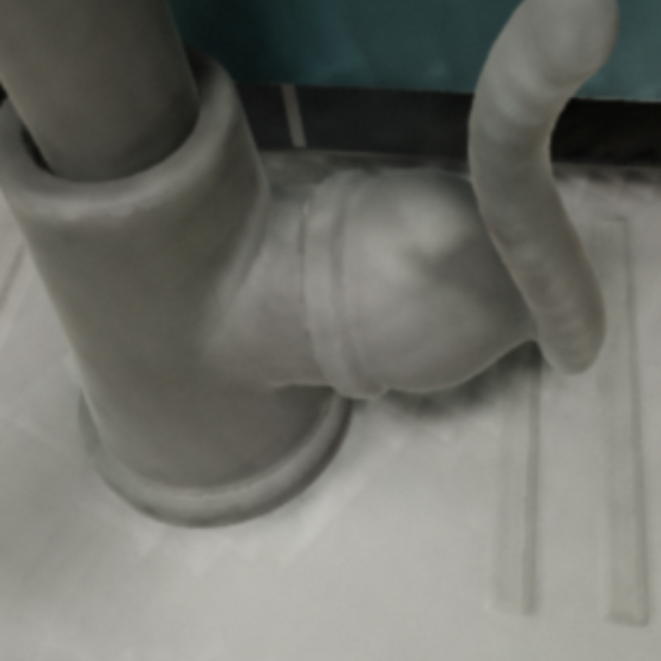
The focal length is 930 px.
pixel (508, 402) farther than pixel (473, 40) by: 3.9 cm
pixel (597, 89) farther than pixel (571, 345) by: 2.2 cm
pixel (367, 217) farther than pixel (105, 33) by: 3.0 cm
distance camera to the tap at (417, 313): 11.7 cm
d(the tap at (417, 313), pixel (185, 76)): 4.0 cm
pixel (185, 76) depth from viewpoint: 10.5 cm
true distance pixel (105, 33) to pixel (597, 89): 7.4 cm
